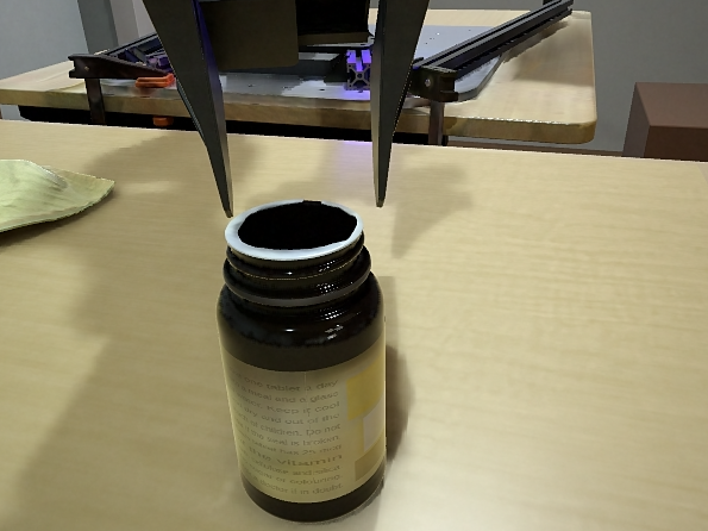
Operator: Depth check: which is nearer the camera, the dark brown bottle at <295, 354> or the surface at <22, 143>?
Robot: dark brown bottle at <295, 354>
Operator: Depth check: which is nearer the camera, the surface at <331, 355> or the surface at <63, 114>?
Robot: surface at <331, 355>
Operator: Depth check: which is nearer the camera, the surface at <290, 495> or the surface at <484, 441>?
Robot: surface at <290, 495>
Operator: Depth check: which is nearer the camera, the surface at <481, 282> or the surface at <671, 506>?
Robot: surface at <671, 506>
Operator: need distance the surface at <63, 114> to the dark brown bottle at <295, 354>
Measure in centimeters. Leave out the unit.
Robot: 69.5
